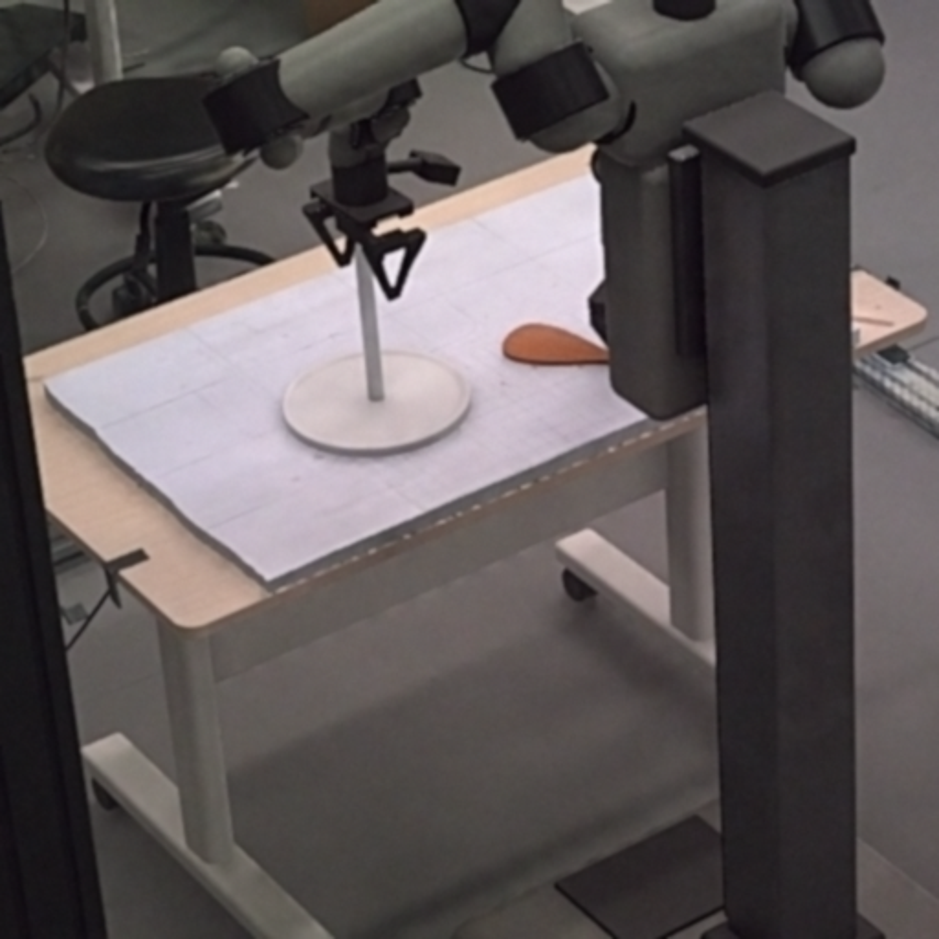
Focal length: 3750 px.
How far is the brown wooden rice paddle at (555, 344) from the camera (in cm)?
425.3
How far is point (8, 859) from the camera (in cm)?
244.8
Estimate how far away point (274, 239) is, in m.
5.79
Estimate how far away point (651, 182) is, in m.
3.48
